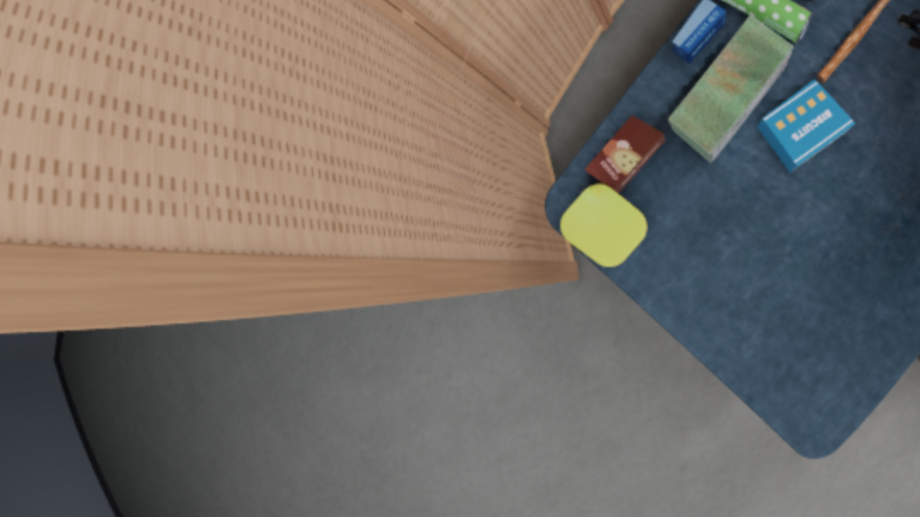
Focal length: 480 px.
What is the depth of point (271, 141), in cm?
50.8
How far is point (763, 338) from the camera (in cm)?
75.1
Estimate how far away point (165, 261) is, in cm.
34.5
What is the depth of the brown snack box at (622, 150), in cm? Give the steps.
Physical size ≈ 7.7 cm
Opposite edges: (609, 139), (642, 167)
Size in pixels = √((642 − 609)² + (167 − 139)²) = 43 px
Distance = focal length × physical size ÷ size in pixels = 480 × 7.7 ÷ 43 = 86.0 cm
